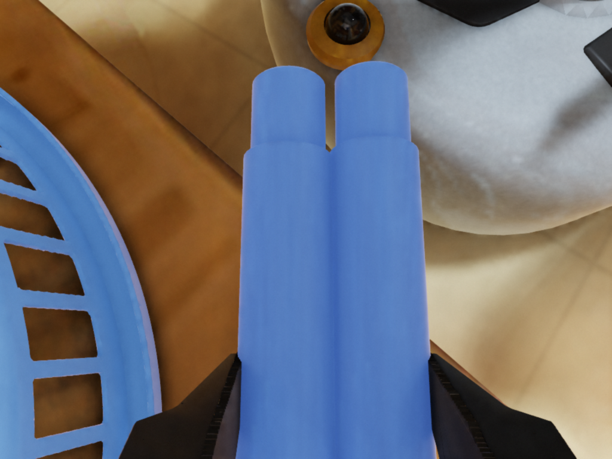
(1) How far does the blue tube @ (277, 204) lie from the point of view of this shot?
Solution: 11.4 cm
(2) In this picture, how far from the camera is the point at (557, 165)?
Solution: 47.3 cm
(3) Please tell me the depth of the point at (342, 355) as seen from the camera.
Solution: 11.1 cm
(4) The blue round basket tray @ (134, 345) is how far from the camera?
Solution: 18.7 cm
